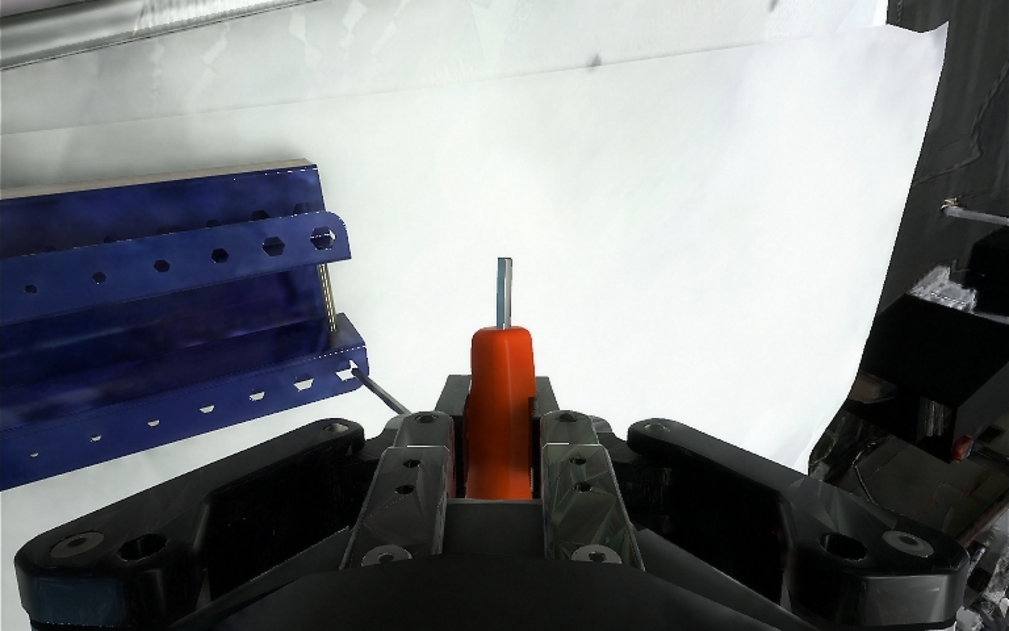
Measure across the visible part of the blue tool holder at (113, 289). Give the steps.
True size ~ 12.2 cm
Edge pixels: (159, 173), (185, 439)
Apparent size = sqrt((185 - 159)**2 + (439 - 173)**2) = 267 px
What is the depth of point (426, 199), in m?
0.353
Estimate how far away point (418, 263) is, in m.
0.366
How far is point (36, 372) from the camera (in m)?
0.284
